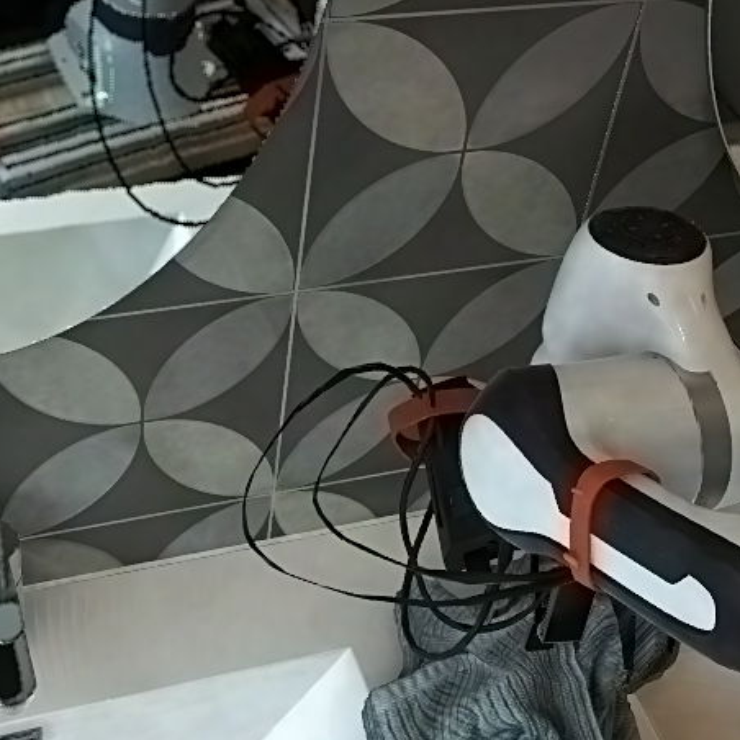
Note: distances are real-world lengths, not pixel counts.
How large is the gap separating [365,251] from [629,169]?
21.1cm

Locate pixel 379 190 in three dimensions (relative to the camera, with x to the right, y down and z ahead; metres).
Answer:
(0.007, -0.126, 1.079)

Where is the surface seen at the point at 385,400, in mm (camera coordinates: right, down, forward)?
(13, 25, 1240)

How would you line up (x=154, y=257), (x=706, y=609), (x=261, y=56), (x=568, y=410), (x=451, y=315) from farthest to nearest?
(x=451, y=315), (x=154, y=257), (x=261, y=56), (x=568, y=410), (x=706, y=609)

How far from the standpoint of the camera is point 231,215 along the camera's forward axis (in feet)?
3.446

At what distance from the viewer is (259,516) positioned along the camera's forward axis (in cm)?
129.1

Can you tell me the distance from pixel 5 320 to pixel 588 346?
40.4cm

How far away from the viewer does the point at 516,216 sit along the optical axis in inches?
44.97

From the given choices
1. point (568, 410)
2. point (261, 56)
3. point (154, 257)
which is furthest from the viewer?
point (154, 257)

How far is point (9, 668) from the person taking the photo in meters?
1.075

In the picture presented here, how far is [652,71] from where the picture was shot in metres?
1.085

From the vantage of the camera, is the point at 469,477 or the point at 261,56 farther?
the point at 261,56

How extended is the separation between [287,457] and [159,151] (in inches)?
13.70

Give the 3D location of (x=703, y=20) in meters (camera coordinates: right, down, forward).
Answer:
(0.233, -0.244, 1.067)

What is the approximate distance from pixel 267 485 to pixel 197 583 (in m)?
0.104

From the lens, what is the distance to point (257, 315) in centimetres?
112.5

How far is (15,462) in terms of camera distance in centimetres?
114.9

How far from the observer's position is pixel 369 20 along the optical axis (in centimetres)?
97.6

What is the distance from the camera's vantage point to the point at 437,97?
1.038 meters

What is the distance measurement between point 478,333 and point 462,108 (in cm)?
22.6

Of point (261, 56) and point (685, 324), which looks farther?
point (261, 56)

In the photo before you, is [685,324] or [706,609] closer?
[706,609]

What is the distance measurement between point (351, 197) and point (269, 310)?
0.110m
